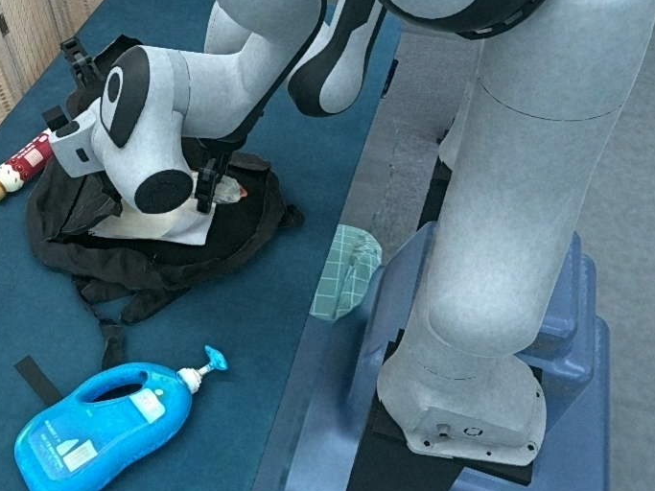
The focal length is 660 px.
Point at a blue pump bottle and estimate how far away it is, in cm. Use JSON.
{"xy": [62, 477], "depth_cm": 81.4}
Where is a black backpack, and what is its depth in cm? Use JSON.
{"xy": [240, 230], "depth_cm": 110.9}
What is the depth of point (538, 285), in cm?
56.2
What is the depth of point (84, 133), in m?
0.803
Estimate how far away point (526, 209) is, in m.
0.535
